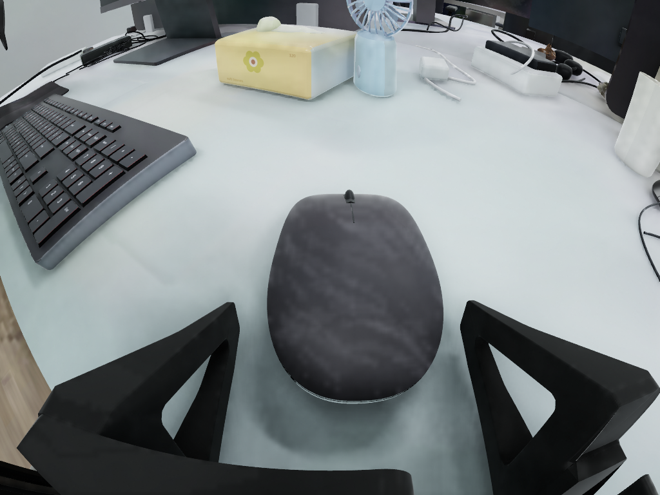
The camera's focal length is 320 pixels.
How far to the side of the end effector does the black keyboard at (62, 201) lie? Measure in inches. Round it.
7 inches left
Which vertical adjustment, up or down in the camera picture, aims the jaws straight at the yellow tissue box at (329, 56)?
up
gripper to the spot at pixel (354, 60): go left or go right?
right
Is the white rectangular box at (542, 80) less than 6.9 inches from the gripper's fingertips?
no
Looking through the gripper camera, what's the vertical distance between the gripper's aim line and the small blue fan at (372, 71)? Measure in inches. Round it.
4 inches up
What advance is still needed to bring the fingertips level with the yellow tissue box at (329, 56)? Measure in inches. Round it.
around 9 inches
Determine the axial distance between the fingertips and the small blue fan at (372, 71). Measure in inches. Round it.
around 9 inches
